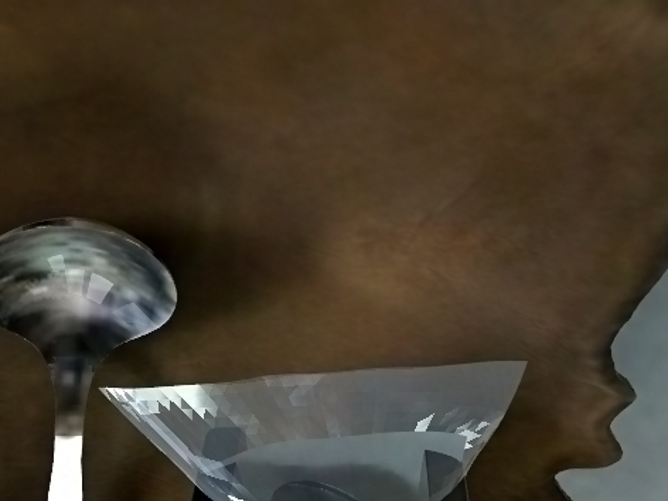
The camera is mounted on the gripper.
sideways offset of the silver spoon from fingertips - Left by 5 centimetres
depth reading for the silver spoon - 12 centimetres
